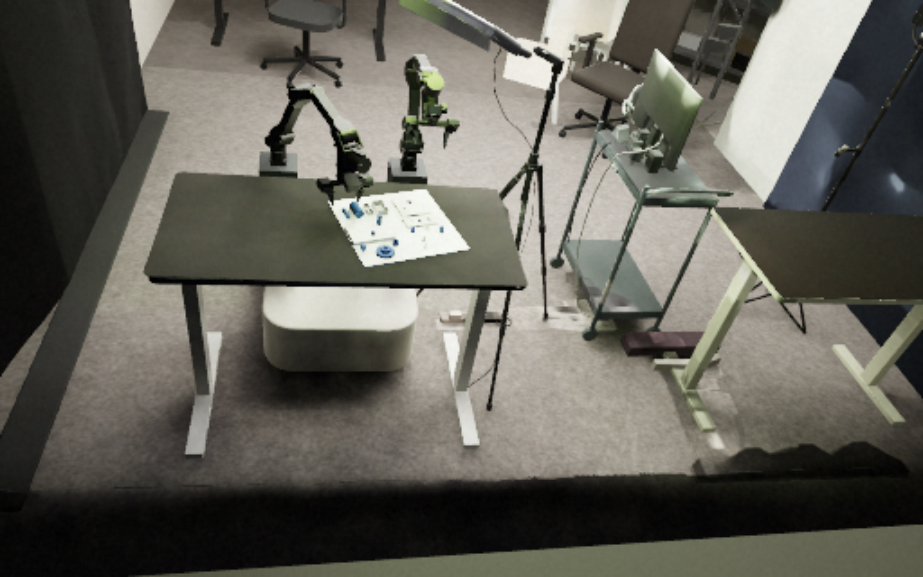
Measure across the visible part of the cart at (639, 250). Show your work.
Real span ≈ 67.0 cm
Edge pixels: (570, 214), (683, 273)
Span in pixels = √((683 − 570)² + (273 − 214)²) = 127 px
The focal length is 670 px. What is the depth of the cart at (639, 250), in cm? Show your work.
Distance = focal length × real span / span in pixels = 670 × 67.0 / 127 = 353.5 cm
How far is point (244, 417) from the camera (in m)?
2.693
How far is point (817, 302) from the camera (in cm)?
248.6
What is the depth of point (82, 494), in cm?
234.2
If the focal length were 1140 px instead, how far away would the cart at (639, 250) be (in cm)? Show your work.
Distance = focal length × real span / span in pixels = 1140 × 67.0 / 127 = 601.4 cm
